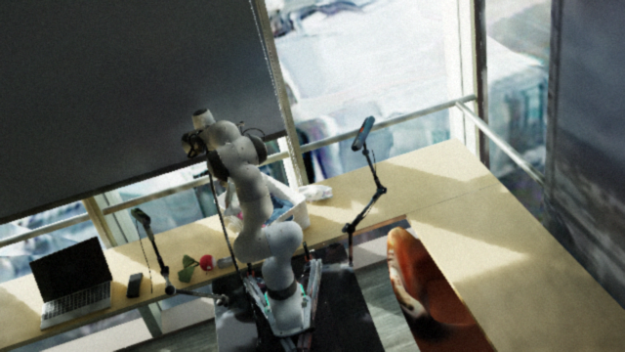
distance from camera to the black rectangular box at <136, 287>: 2.73 m
nearest pick (the red plush radish at <209, 264>, the spot at <167, 348>): the red plush radish at <209, 264>
the spot at <232, 221> or the spot at <330, 351> farther away: the spot at <232, 221>
the spot at <124, 309> distance from viewpoint: 2.67 m
distance camera to the white cloth at <325, 193>: 3.01 m
which nearer the laptop at <62, 277> or the spot at <570, 259>: the spot at <570, 259>
